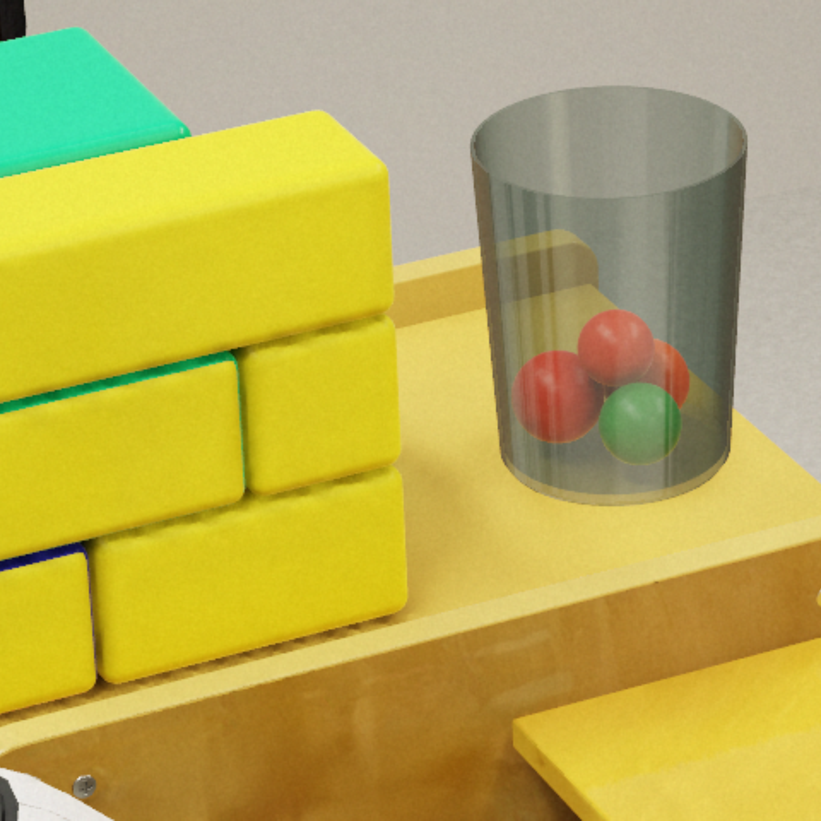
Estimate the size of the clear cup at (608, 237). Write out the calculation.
Real size ≈ 15.4 cm
Opposite edges: (608, 85), (608, 505)
Size in pixels = 505 − 85 = 420 px
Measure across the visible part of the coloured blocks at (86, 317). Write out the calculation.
Real size ≈ 23.2 cm
Opposite edges: (55, 30), (127, 680)
Size in pixels = √((127 − 55)² + (680 − 30)²) = 654 px
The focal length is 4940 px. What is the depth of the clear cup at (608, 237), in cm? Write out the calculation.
Depth = focal length × real size / size in pixels = 4940 × 15.4 / 420 = 181.1 cm
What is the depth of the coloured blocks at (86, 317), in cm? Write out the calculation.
Depth = focal length × real size / size in pixels = 4940 × 23.2 / 654 = 175.2 cm
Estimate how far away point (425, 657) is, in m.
1.655
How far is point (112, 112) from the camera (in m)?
1.673
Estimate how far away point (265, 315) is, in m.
1.631
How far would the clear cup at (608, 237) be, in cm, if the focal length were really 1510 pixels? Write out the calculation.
Depth = focal length × real size / size in pixels = 1510 × 15.4 / 420 = 55.4 cm
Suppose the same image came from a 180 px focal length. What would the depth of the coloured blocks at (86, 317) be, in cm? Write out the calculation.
Depth = focal length × real size / size in pixels = 180 × 23.2 / 654 = 6.4 cm
